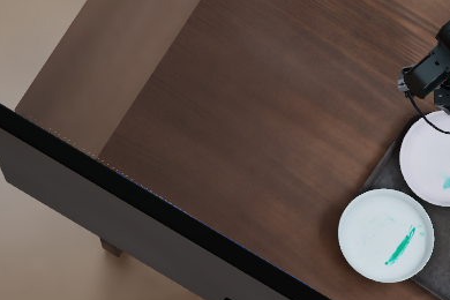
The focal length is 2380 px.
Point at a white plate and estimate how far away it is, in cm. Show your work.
Pixel: (404, 244)
Edge pixels: (338, 235), (433, 235)
Size in the image = 433 − 338 = 95 px
Physical size ≈ 18.4 cm
Distance = focal length × physical size / size in the image = 2380 × 18.4 / 95 = 461.0 cm
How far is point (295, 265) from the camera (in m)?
4.52
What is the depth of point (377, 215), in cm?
453.9
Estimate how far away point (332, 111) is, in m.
4.59
